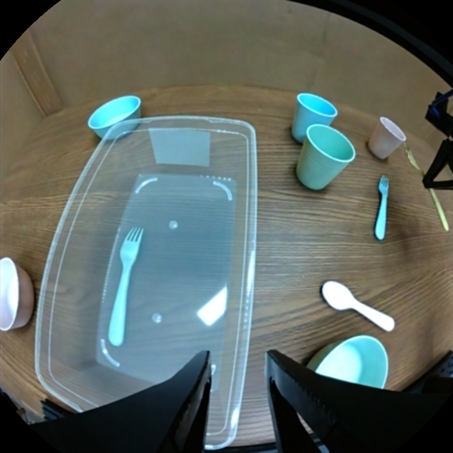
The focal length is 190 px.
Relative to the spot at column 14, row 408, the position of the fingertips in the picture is higher.
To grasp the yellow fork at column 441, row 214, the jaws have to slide right.
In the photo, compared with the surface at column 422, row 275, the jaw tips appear lower.
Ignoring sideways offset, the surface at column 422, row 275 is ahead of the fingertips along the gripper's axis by 155 millimeters.
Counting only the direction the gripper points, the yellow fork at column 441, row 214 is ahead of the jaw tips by 82 millimeters.
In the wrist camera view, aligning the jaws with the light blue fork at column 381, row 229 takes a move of 257 millimeters to the right and 52 millimeters up.
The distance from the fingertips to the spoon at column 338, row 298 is 205 millimeters.
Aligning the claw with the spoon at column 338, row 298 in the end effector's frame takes 143 millimeters to the right and 37 millimeters down.
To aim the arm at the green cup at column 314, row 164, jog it 114 millimeters to the right and 143 millimeters up.
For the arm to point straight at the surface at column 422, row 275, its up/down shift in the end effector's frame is 36 millimeters down.
